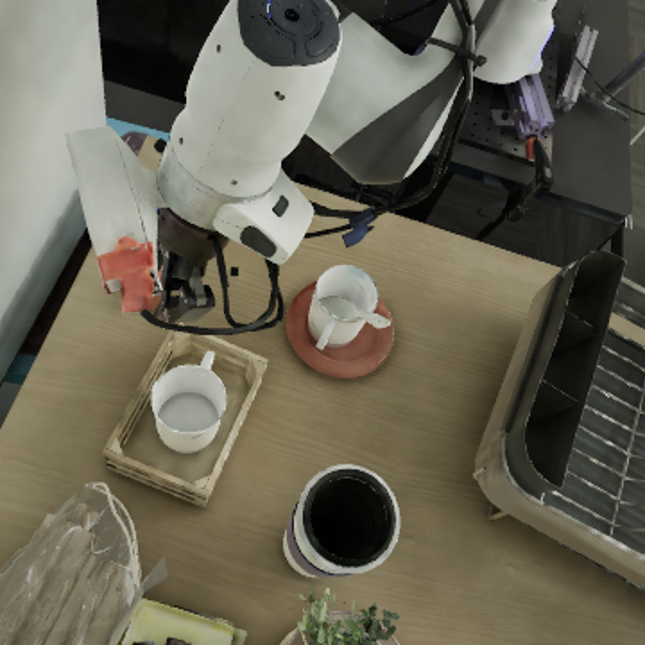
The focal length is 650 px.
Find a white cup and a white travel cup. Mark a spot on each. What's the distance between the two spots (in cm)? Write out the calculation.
White cup: at (185, 411), depth ≈ 70.4 cm
White travel cup: at (332, 520), depth ≈ 68.8 cm
Gap in the image plane ≈ 19.7 cm
Depth gap = 70.4 − 68.8 = 1.6 cm
Distance = √(gap in the image plane² + depth gap²) = √(19.7² + 1.6²) = 19.8 cm
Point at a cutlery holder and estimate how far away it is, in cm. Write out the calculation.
Position in the image: (545, 429)
Edge pixels: (525, 360), (592, 379)
Apparent size = √((592 − 525)² + (379 − 360)²) = 70 px
Real size ≈ 7.1 cm
Depth = focal length × real size ÷ apparent size = 650 × 7.1 ÷ 70 = 65.9 cm
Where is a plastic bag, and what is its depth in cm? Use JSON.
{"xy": [52, 579], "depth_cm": 53.6}
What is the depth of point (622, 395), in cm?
81.5
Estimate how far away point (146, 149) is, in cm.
86.8
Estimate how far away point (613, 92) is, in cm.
114.1
